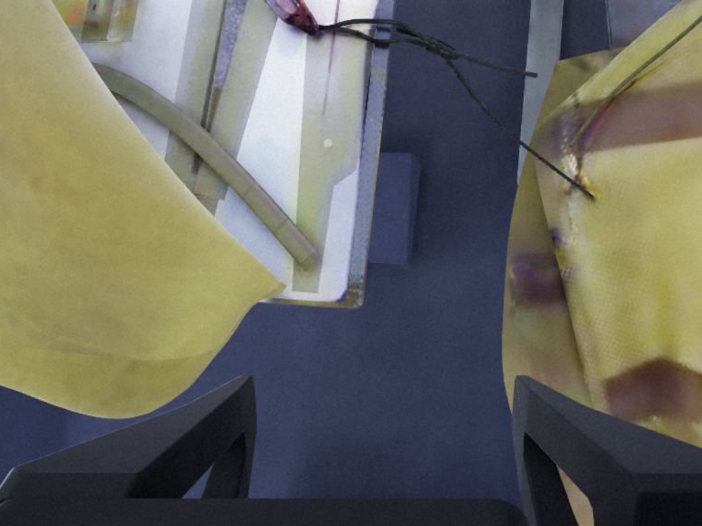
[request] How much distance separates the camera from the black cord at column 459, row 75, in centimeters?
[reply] ~61.4 cm.
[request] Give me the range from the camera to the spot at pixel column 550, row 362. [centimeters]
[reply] ~79.9 cm.
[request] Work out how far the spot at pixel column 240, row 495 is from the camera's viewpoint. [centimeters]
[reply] ~16.9 cm.
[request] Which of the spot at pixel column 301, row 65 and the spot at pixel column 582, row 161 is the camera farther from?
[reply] The spot at pixel column 582, row 161.
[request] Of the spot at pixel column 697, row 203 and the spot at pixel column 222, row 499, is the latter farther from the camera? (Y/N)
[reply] N.
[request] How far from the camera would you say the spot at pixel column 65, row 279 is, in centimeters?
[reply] ~35.2 cm.
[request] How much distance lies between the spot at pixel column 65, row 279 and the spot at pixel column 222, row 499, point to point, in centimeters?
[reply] ~27.1 cm.
